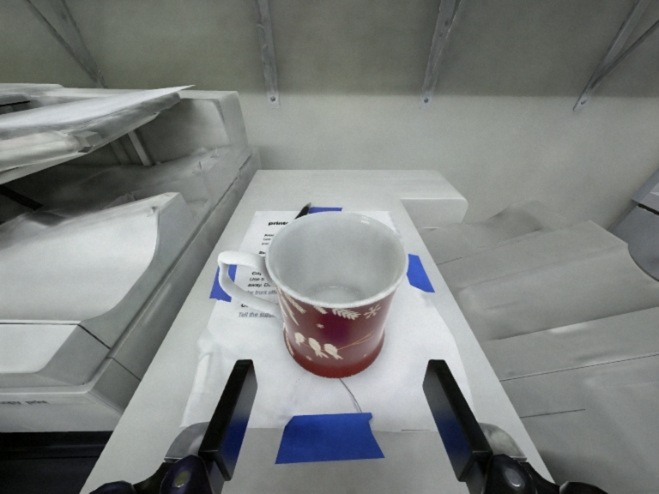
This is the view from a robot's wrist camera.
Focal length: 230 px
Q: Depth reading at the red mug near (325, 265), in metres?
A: 0.217m
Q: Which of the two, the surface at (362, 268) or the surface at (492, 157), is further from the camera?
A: The surface at (492, 157)
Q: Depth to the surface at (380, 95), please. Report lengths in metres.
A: 0.586m
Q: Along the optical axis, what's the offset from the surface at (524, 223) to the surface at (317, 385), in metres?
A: -0.203m
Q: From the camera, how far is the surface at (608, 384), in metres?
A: 0.220m
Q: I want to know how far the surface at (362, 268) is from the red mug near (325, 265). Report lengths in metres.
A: 0.035m
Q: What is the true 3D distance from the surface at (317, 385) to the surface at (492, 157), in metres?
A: 0.812m
